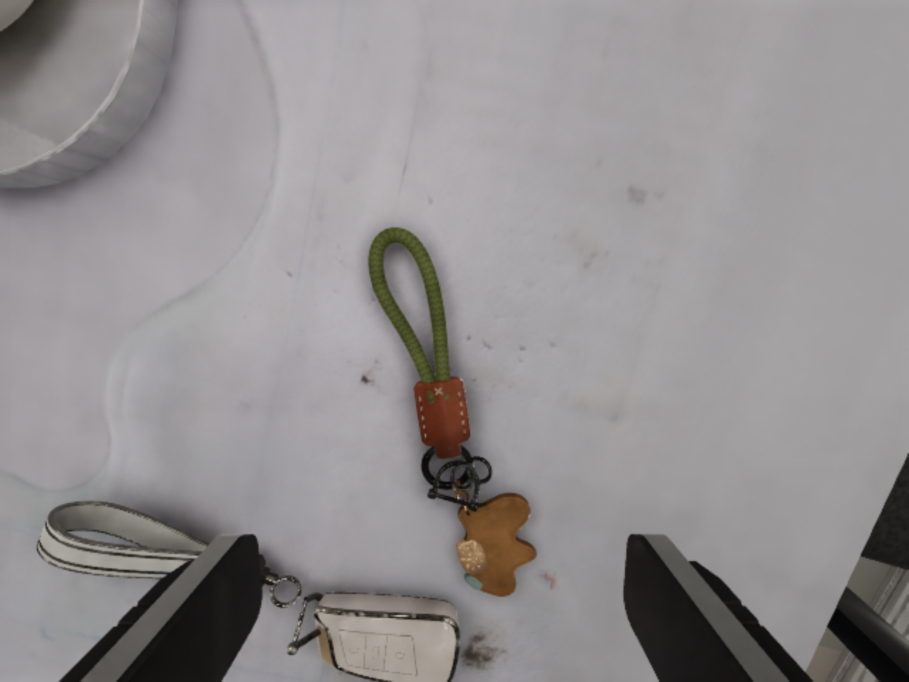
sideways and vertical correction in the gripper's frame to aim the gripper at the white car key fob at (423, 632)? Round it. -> The gripper should go 0.01 meters left and 0.10 meters down.
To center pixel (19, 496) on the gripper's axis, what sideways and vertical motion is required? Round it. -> Aligning the claw with pixel (19, 496) in the gripper frame takes 0.21 meters left and 0.04 meters down.
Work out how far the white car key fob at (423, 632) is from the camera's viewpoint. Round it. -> Roughly 0.18 meters.
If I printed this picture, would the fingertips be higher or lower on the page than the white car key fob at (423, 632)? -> The fingertips are higher in the picture.
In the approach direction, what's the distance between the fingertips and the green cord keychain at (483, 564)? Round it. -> The green cord keychain at (483, 564): 0.08 meters.
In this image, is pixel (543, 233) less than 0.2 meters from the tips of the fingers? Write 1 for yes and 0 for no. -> 1
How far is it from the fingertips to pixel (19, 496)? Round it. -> That's about 0.23 meters.
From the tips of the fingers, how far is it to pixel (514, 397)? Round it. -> Roughly 0.09 meters.
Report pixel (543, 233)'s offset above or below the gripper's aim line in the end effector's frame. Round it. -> For the arm to point straight at pixel (543, 233), its up/down shift in the gripper's own frame is 0.09 meters up.
